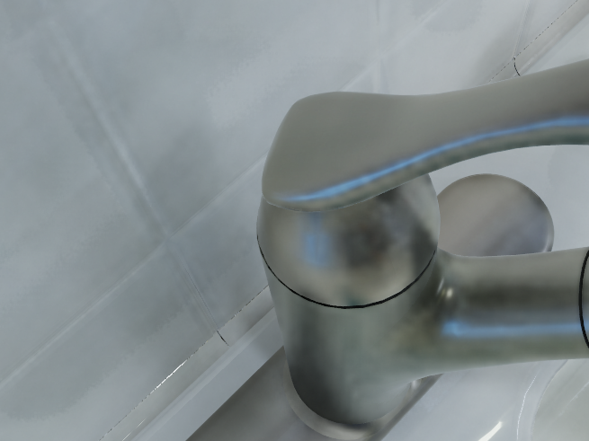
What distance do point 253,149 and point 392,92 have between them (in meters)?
0.086

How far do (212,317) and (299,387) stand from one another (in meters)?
0.058

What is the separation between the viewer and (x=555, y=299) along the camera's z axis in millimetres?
199

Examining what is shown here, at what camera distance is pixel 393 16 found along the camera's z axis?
28.0 cm

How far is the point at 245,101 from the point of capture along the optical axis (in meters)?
0.243

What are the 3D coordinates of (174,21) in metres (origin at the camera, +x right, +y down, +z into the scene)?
(-0.032, -0.052, 0.195)

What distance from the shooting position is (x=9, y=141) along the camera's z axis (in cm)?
18.0

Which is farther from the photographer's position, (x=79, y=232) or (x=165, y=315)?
(x=165, y=315)

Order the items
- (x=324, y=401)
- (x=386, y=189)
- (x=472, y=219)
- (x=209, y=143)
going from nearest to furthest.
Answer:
(x=386, y=189), (x=209, y=143), (x=324, y=401), (x=472, y=219)

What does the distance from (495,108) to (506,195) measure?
0.241 m

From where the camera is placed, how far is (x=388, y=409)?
12.33 inches

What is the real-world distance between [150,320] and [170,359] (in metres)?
0.045

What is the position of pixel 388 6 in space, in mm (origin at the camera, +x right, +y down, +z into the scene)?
(35, -79, 273)

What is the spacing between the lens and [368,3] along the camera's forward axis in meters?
0.260

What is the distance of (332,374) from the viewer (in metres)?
0.255

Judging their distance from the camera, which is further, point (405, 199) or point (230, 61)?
point (230, 61)

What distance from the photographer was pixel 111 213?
229mm

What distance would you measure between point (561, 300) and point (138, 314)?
158mm

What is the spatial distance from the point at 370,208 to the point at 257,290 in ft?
0.622

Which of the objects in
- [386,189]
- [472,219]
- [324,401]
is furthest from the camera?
[472,219]

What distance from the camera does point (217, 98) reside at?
0.231m

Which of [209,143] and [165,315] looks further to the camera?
[165,315]

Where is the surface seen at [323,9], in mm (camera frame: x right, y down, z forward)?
(9, -69, 242)
